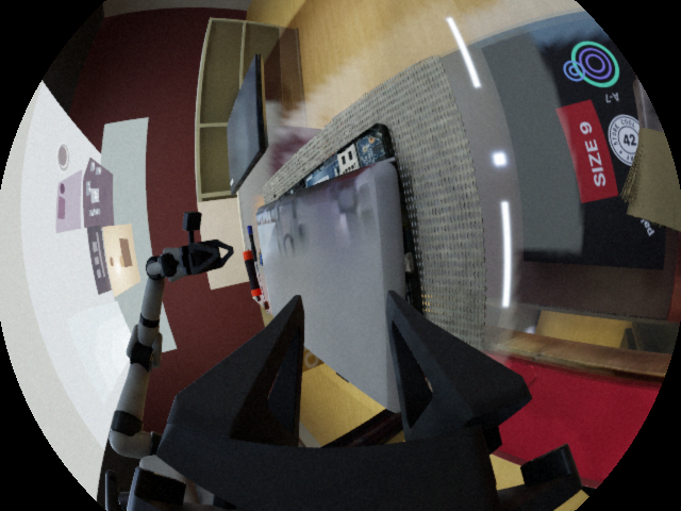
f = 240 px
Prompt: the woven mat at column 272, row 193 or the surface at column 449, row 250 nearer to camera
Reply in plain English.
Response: The surface at column 449, row 250 is the nearer one.

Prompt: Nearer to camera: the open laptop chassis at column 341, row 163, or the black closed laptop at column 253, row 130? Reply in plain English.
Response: That's the open laptop chassis.

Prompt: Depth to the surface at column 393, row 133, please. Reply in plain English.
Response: 17.9 cm or so.

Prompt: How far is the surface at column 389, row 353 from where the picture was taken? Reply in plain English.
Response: Somewhere near 19.2 cm.

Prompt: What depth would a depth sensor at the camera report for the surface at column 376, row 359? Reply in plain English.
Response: Its depth is about 20.7 cm.

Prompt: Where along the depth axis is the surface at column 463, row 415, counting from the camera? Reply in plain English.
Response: Looks like 3.8 cm.

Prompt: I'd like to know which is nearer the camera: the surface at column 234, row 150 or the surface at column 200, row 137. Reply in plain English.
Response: That's the surface at column 234, row 150.

